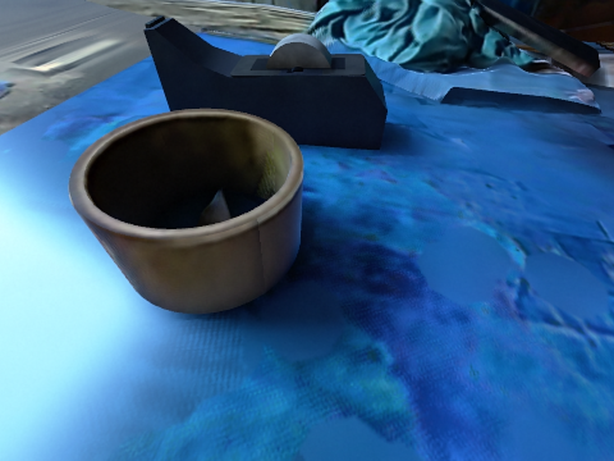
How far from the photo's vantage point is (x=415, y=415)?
0.100 m

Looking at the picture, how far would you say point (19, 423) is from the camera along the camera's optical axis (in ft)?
0.328

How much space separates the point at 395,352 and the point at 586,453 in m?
0.066

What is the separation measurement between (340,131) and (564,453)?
7.57 inches

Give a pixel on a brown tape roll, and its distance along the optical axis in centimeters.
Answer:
[233,277], 11.1 centimeters

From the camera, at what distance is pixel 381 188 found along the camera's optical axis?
18.4 cm

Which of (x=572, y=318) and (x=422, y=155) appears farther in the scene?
(x=422, y=155)

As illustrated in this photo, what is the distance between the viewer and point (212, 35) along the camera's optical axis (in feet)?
1.289

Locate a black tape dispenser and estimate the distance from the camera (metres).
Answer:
(319, 109), 0.198 metres

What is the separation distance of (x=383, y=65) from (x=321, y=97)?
155 millimetres

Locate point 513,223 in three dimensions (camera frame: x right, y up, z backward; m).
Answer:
(0.120, 0.004, -0.165)

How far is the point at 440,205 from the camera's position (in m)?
0.174

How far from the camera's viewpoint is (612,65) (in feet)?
1.064

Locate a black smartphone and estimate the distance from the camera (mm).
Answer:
[539, 33], 307 mm

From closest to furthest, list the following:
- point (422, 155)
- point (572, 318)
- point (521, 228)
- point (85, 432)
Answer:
point (85, 432) → point (572, 318) → point (521, 228) → point (422, 155)

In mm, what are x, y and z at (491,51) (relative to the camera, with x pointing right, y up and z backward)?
(200, 192, -307)

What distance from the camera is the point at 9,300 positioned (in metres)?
0.130

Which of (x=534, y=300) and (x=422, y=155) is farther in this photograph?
(x=422, y=155)

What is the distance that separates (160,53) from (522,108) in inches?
12.12

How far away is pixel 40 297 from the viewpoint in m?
0.131
